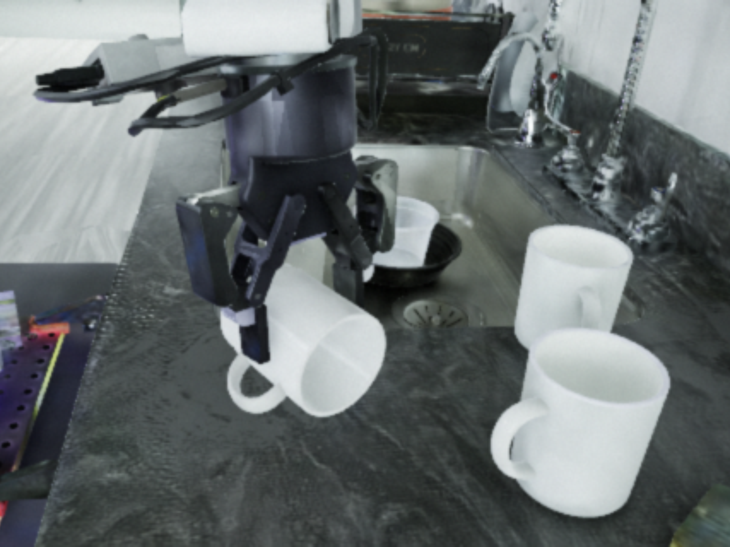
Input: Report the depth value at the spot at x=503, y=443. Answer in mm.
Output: 407mm
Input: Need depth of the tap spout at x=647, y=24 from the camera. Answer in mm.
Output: 780mm
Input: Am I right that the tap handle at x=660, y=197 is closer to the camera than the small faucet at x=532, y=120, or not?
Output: Yes
